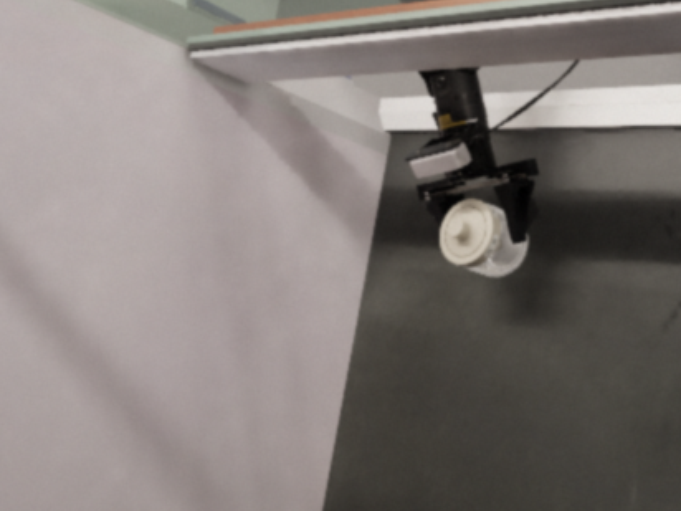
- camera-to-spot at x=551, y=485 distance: 1.32 metres
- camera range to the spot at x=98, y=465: 1.31 metres
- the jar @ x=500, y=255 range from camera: 1.33 metres
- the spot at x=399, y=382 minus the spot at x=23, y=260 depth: 0.28 metres
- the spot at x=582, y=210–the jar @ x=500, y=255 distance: 0.13 metres
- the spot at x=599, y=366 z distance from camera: 1.31 metres
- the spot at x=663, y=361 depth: 1.25 metres
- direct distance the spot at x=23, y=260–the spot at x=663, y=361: 0.70 metres
